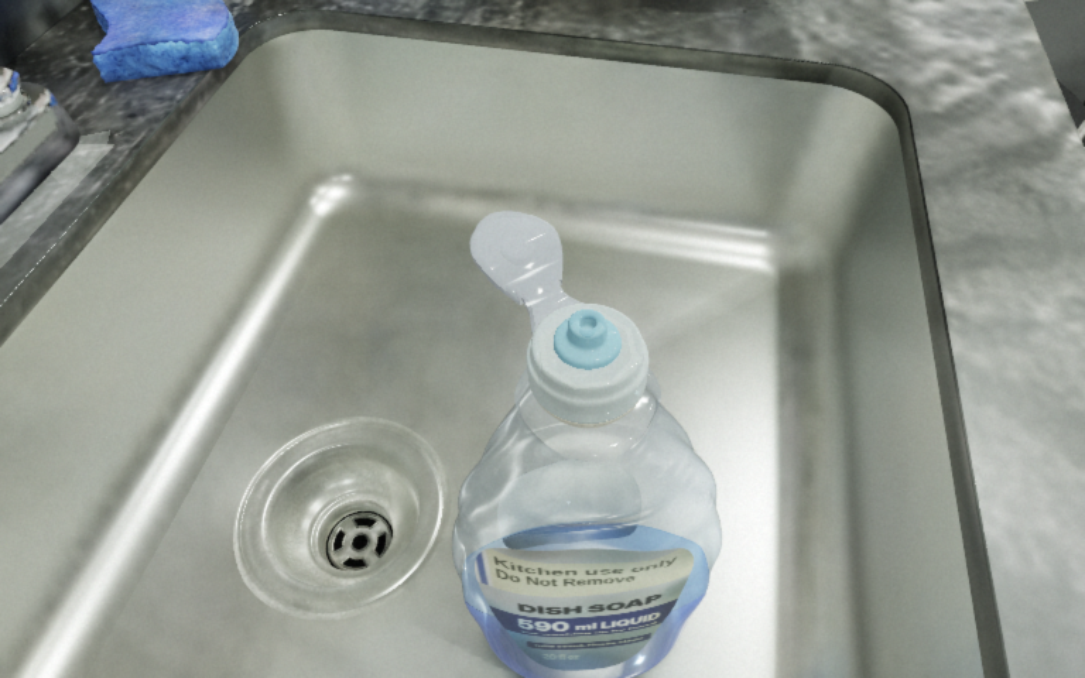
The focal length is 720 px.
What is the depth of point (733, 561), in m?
0.383
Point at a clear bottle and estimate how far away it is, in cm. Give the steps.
Location: (623, 575)
Endpoints: (454, 523), (720, 523)
Apparent span = 720 - 454 = 266 px
Physical span ≈ 9.4 cm
Depth = focal length × physical span / apparent span = 720 × 9.4 / 266 = 25.4 cm
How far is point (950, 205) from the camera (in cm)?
34.5
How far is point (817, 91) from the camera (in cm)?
43.8
